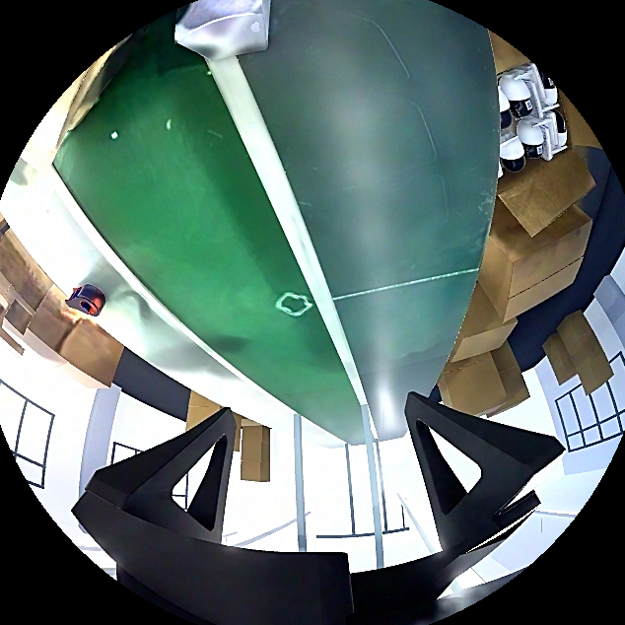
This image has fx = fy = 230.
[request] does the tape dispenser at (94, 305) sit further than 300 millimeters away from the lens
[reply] yep
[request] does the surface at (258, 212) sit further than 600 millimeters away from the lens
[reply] nope
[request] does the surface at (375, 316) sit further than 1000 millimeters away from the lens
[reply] nope
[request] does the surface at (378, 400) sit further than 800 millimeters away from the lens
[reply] yep
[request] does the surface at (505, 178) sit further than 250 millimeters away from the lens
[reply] yep
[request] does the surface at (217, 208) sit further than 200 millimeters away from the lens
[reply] yep
